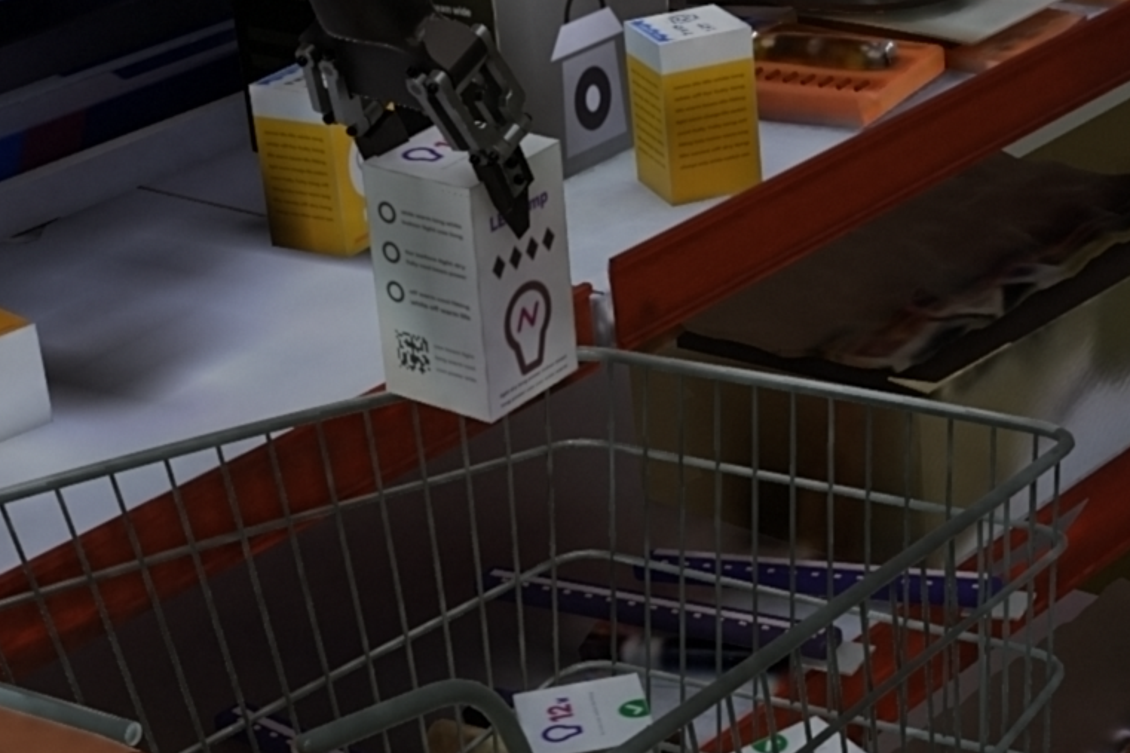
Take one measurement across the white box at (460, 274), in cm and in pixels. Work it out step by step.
Physical span ≈ 9.2 cm
Edge pixels: (374, 281), (569, 266)
Span in pixels = √((569 - 374)² + (281 - 266)²) = 196 px
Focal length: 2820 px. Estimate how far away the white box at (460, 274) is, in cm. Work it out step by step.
Depth = focal length × physical span / span in pixels = 2820 × 9.2 / 196 = 132.4 cm
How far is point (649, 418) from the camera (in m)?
2.019
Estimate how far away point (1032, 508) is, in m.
1.301
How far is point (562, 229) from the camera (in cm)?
131.0
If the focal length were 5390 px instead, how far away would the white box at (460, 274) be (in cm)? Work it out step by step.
Depth = focal length × physical span / span in pixels = 5390 × 9.2 / 196 = 253.0 cm
